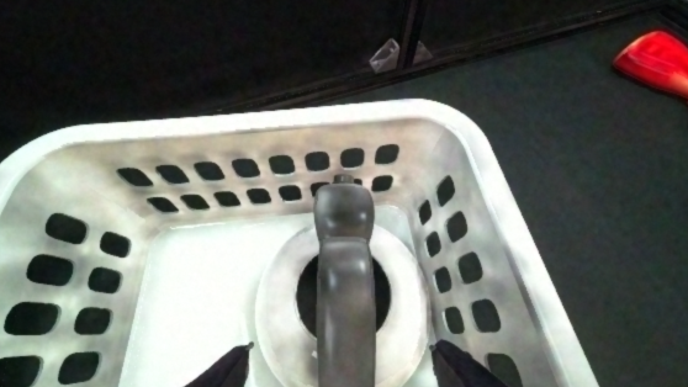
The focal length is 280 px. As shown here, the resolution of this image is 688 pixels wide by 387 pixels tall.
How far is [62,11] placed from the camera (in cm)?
18.8

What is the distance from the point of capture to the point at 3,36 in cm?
18.9

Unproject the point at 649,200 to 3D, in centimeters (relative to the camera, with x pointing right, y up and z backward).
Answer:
(28.9, -0.4, -26.7)

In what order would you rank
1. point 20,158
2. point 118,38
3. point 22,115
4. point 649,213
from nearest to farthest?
1. point 20,158
2. point 118,38
3. point 22,115
4. point 649,213

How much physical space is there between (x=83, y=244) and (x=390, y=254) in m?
0.20

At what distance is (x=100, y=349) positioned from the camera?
18.7 centimetres

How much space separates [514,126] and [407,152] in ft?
0.61

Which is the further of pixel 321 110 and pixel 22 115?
pixel 22 115

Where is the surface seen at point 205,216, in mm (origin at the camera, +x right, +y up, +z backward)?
(-117, -18, -240)

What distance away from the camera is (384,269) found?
0.543ft

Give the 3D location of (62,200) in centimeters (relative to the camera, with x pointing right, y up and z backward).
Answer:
(-17.2, -0.3, -17.2)

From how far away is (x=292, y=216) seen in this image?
9.87 inches

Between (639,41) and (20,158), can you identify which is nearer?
(20,158)

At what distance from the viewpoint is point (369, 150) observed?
192mm

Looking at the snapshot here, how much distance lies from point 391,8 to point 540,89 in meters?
0.21

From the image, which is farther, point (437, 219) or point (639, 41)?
point (639, 41)

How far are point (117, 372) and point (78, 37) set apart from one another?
24.3 cm

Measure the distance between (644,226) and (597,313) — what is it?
0.337 ft

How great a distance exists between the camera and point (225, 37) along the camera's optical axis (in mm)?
241

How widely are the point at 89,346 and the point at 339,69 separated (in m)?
0.32

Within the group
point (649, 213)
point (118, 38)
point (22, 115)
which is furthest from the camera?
point (649, 213)

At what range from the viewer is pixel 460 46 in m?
0.34

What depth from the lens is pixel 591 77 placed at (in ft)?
1.12
